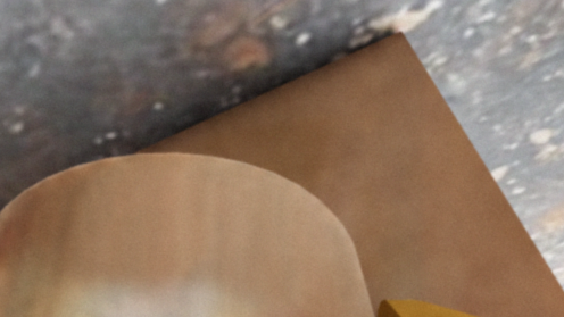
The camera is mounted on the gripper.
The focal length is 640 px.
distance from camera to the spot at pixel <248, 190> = 7.6 cm
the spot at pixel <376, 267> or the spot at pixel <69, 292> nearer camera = the spot at pixel <69, 292>
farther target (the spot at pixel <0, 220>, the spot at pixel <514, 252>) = the spot at pixel <514, 252>
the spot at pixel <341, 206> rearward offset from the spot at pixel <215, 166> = 12.3 cm
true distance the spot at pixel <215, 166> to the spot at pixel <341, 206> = 12.7 cm
